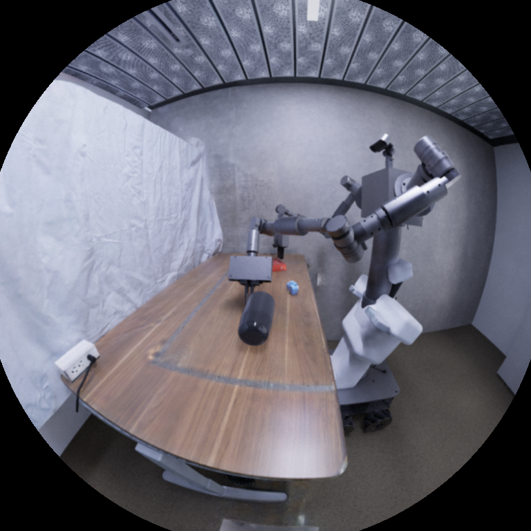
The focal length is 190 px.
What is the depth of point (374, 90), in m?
1.007
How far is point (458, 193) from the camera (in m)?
1.171
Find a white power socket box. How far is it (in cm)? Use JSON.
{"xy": [73, 362], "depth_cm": 28.5}
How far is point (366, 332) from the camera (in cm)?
77.2
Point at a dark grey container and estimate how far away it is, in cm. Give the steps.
Position in the image: (261, 312)
Opposite edges: (242, 314), (272, 323)
Size in pixels = sqrt((272 - 242)^2 + (323 - 314)^2) = 31 px
Actual size: about 8.8 cm
Distance from the camera = focal length * actual size / size in pixels = 190 * 8.8 / 31 = 53.9 cm
